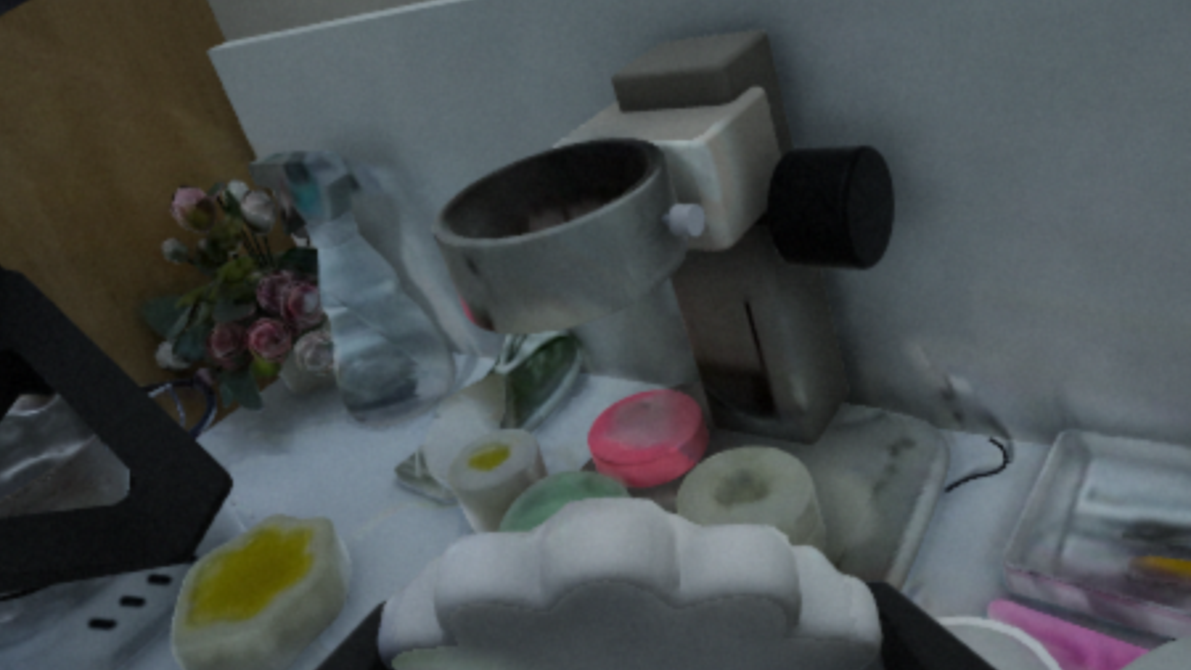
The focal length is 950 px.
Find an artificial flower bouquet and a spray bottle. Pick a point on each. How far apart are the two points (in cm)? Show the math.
Artificial flower bouquet: pixel (231, 319), depth ≈ 61.4 cm
Spray bottle: pixel (371, 369), depth ≈ 61.5 cm
Gap in the image plane ≈ 9.6 cm
Depth gap = 61.5 − 61.4 = 0.1 cm
Total distance = √(gap in the image plane² + depth gap²) = √(9.6² + 0.1²) = 9.6 cm
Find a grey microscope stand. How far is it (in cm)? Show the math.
Position in the image: (747, 297)
Edge pixels: (577, 128), (931, 517)
Size in pixels = √((931 − 577)² + (517 − 128)²) = 526 px
Physical size ≈ 23.0 cm
Depth = focal length × physical size ÷ size in pixels = 950 × 23.0 ÷ 526 = 41.5 cm
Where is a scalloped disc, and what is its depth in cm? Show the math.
Position in the image: (512, 663)
Edge pixels: (378, 644), (881, 632)
Size in pixels = √((881 − 378)² + (644 − 632)²) = 503 px
Physical size ≈ 4.4 cm
Depth = focal length × physical size ÷ size in pixels = 950 × 4.4 ÷ 503 = 8.3 cm
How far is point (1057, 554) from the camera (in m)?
0.381
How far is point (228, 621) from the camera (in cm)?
45.7
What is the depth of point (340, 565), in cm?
49.1
